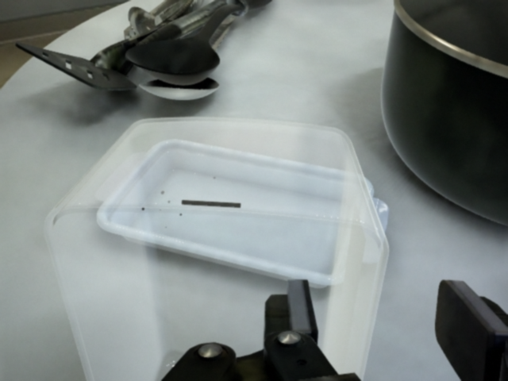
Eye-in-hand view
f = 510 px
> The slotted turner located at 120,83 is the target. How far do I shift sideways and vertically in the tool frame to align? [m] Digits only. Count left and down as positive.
+0.163, -0.066
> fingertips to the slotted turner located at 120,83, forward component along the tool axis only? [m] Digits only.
0.287
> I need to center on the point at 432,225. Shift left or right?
right
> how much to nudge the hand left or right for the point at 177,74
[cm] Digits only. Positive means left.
+10.8
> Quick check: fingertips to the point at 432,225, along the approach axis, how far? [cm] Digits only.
16.4
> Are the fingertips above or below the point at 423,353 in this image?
above
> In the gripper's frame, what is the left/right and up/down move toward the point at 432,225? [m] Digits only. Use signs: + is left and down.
-0.072, +0.022
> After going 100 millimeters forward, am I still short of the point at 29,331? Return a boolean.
false
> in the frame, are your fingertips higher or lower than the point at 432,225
lower
